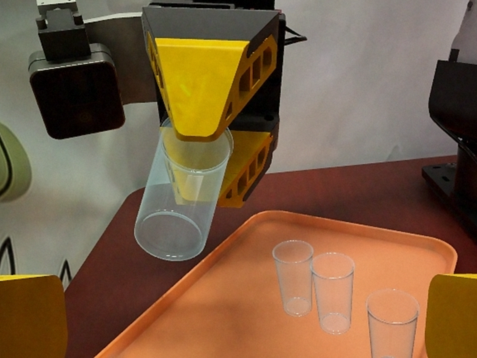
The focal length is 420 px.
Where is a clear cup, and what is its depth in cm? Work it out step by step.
Location: (192, 164)
Edge pixels: (165, 259), (195, 141)
Size in pixels = √((195 - 165)² + (259 - 141)²) = 122 px
Real size ≈ 4.3 cm
Distance from the camera = focal length · real size / size in pixels = 420 · 4.3 / 122 = 14.8 cm
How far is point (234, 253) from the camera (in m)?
0.43
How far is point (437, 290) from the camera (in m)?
0.07
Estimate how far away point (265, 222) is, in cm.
48.3
